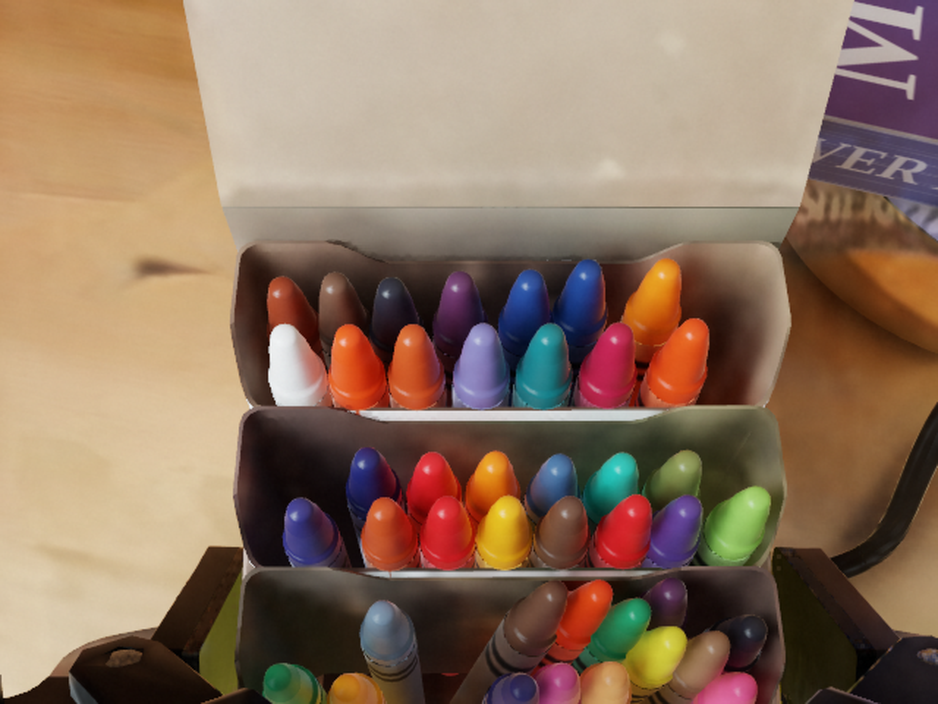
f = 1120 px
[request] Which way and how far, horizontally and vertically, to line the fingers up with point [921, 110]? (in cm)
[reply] right 7.6 centimetres and up 7.7 centimetres
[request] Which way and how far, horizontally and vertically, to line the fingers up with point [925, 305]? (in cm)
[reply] right 9.4 centimetres and up 3.5 centimetres
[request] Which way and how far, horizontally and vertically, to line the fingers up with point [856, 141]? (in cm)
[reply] right 6.6 centimetres and up 7.1 centimetres
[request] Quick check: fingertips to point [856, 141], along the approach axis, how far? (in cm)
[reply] 3.4 centimetres
